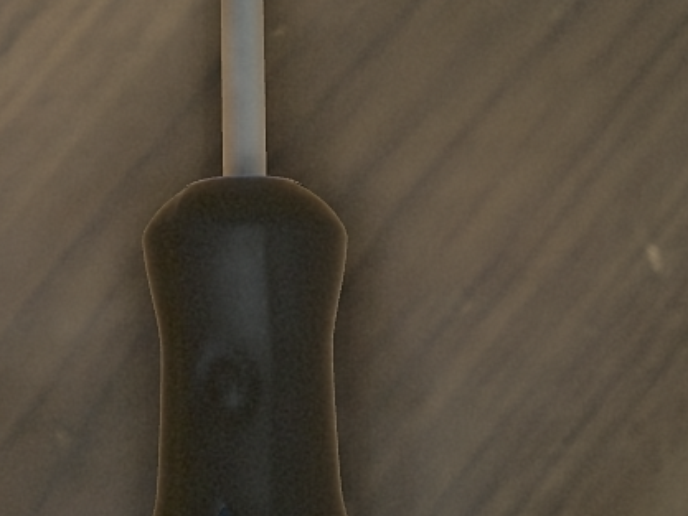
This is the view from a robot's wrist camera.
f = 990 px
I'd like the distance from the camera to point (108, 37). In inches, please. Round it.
6 inches
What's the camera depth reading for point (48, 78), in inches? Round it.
6 inches
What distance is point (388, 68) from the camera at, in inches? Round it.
6 inches
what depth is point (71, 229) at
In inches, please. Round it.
6 inches
